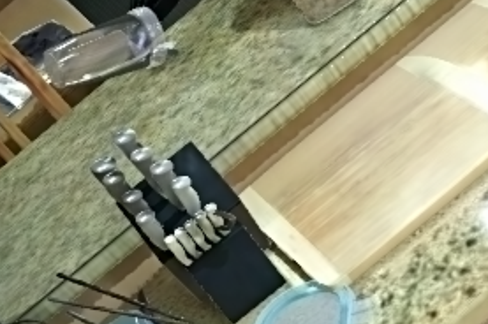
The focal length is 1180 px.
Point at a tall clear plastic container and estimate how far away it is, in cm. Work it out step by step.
Position in the image: (141, 27)
Endpoints: (45, 70), (163, 31)
Span in the image = √((163 - 45)² + (70 - 31)²) = 124 px
Actual span ≈ 20.5 cm
Distance from the camera = focal length × actual span / span in the image = 1180 × 20.5 / 124 = 195.1 cm
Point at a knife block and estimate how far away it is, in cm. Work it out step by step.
Position in the image: (207, 261)
Endpoints: (149, 249), (228, 186)
Span in the image = √((228 - 149)² + (249 - 186)²) = 101 px
Actual span ≈ 12.9 cm
Distance from the camera = focal length × actual span / span in the image = 1180 × 12.9 / 101 = 150.7 cm
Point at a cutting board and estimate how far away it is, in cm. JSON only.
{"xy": [367, 189], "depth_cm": 157.1}
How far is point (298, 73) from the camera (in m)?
1.711
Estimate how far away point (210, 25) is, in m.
2.012
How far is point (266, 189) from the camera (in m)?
1.719
